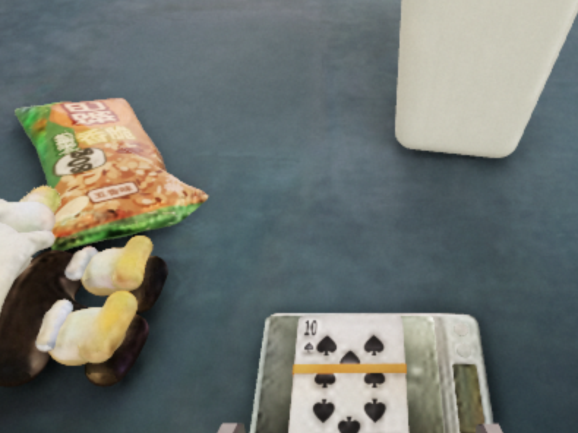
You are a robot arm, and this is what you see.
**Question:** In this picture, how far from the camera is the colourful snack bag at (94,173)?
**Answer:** approx. 0.385 m

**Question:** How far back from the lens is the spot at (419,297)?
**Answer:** approx. 0.312 m

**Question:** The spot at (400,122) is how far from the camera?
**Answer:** approx. 0.375 m

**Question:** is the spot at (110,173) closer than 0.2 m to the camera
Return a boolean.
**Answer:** false

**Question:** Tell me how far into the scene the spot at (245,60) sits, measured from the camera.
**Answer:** approx. 0.503 m

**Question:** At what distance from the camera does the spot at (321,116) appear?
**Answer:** approx. 0.437 m

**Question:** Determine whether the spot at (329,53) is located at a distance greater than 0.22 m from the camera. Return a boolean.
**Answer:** true

